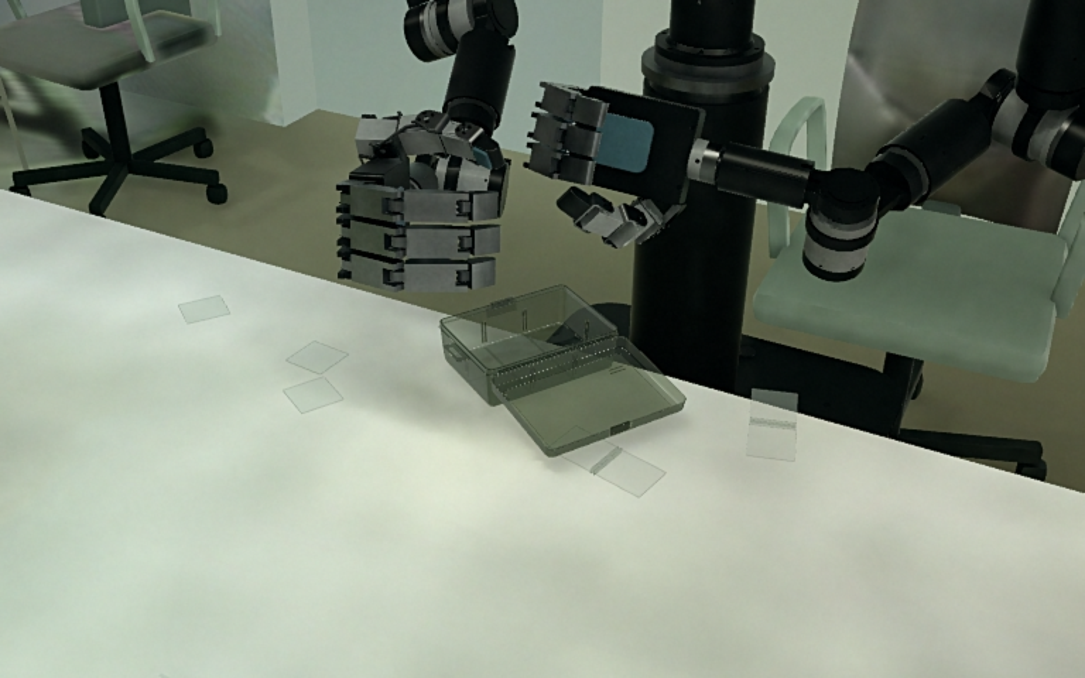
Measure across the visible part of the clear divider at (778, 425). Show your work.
Physical size ≈ 4.7 cm
Edges: (749, 422), (796, 427)
Size in the image = √((796 − 749)² + (427 − 422)²) = 47 px
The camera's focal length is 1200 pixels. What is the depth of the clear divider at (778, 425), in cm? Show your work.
Depth = focal length × physical size / size in the image = 1200 × 4.7 / 47 = 120.0 cm
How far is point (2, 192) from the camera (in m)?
1.659
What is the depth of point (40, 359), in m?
1.305
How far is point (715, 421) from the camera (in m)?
1.218
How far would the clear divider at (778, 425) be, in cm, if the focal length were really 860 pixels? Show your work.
Depth = focal length × physical size / size in the image = 860 × 4.7 / 47 = 86.0 cm
